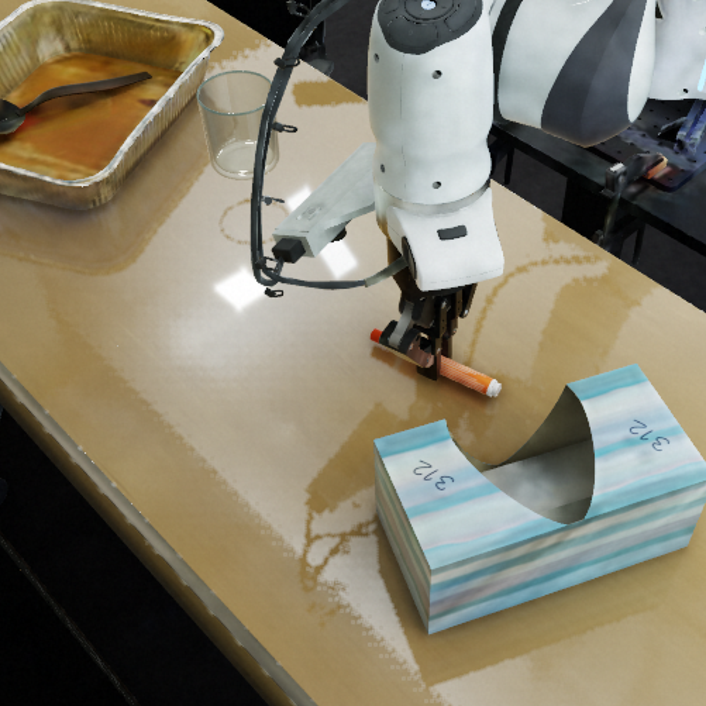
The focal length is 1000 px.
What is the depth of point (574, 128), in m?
0.708
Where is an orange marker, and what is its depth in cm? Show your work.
Location: (465, 378)
Edge pixels: (441, 364), (500, 391)
Size in the image = √((500 − 441)² + (391 − 364)²) = 65 px
Physical size ≈ 5.8 cm
Distance from the camera = focal length × physical size ÷ size in the image = 1000 × 5.8 ÷ 65 = 89.2 cm
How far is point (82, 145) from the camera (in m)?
1.135
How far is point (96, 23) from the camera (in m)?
1.232
